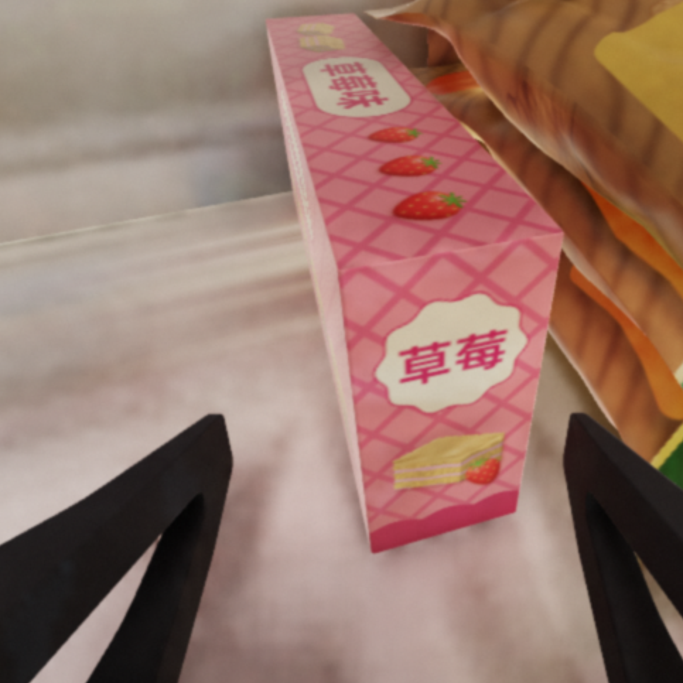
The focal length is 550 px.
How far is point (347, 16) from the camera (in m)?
0.241
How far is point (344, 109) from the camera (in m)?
0.144
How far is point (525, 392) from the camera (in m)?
0.116
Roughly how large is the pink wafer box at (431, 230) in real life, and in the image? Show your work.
True span ≈ 13.9 cm
Endpoints: (394, 55), (494, 518)
Apparent span = √((494 − 394)² + (518 − 55)²) = 474 px
